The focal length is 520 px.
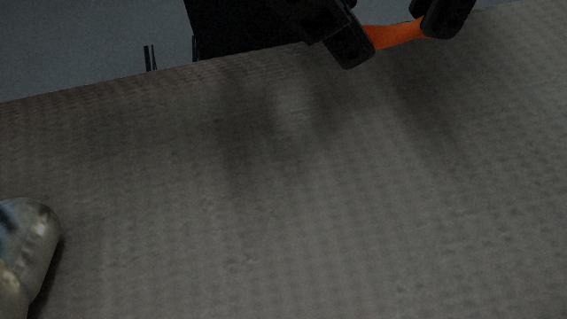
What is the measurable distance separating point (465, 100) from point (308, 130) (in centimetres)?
11.3

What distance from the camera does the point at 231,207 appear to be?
1.082 feet

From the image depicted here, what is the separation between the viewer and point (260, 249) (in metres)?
0.308

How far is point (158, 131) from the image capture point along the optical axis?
0.381 m

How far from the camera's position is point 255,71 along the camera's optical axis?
0.411 meters

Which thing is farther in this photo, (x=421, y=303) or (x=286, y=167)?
(x=286, y=167)

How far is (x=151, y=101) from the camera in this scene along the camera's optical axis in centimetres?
40.3

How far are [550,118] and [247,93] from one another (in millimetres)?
213

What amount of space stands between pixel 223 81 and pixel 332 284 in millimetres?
192

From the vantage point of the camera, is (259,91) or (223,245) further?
(259,91)

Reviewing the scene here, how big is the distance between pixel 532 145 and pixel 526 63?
8.1cm

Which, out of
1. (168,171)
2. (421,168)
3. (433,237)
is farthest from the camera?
(168,171)

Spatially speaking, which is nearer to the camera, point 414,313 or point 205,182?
point 414,313

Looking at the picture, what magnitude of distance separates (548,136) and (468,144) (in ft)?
0.169

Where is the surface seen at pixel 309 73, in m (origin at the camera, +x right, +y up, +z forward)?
(0.020, 0.067, 0.403)

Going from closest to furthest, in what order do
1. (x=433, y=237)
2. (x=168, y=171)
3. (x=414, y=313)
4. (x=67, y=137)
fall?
(x=414, y=313), (x=433, y=237), (x=168, y=171), (x=67, y=137)

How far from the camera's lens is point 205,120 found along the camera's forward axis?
15.05 inches

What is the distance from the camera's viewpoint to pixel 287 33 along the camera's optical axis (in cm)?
55.4

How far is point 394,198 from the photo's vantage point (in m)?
0.320

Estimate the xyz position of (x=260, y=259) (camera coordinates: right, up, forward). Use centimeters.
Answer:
(-1.4, -5.8, 30.4)

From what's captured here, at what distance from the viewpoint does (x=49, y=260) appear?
295 millimetres

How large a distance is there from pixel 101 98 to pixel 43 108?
0.153 feet

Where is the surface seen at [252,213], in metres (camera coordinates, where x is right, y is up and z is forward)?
(-0.019, -0.034, 0.325)
